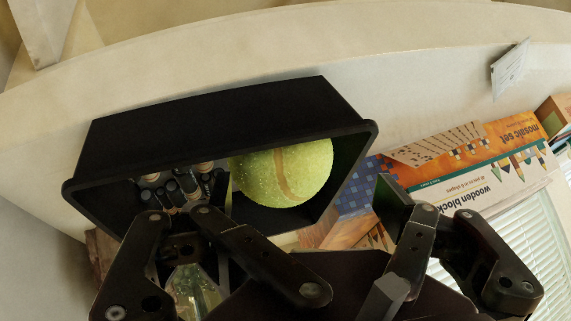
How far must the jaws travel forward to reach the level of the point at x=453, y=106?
Around 11 cm
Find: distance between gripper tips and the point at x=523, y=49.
Around 25 cm
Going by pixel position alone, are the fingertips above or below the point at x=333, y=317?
Above
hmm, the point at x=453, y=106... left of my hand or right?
Right
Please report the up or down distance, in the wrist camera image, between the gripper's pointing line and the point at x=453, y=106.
Up: 3 cm
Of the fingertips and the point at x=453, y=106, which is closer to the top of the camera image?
The point at x=453, y=106
